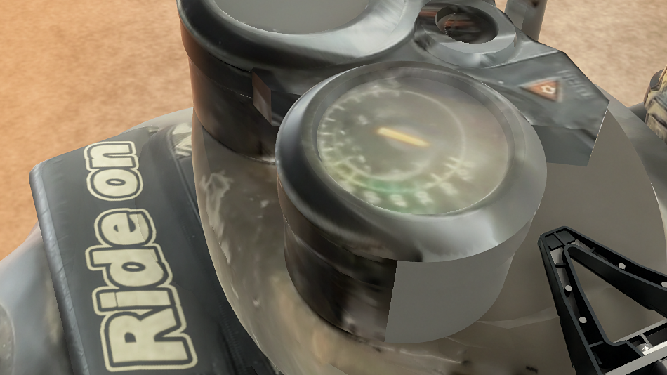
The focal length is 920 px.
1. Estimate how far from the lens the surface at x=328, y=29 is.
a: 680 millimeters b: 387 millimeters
b
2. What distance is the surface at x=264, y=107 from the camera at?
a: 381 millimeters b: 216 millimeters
a
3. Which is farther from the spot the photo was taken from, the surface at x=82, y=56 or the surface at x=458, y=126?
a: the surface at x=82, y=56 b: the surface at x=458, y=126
a
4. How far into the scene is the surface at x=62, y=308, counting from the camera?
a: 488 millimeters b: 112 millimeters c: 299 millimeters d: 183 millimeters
a
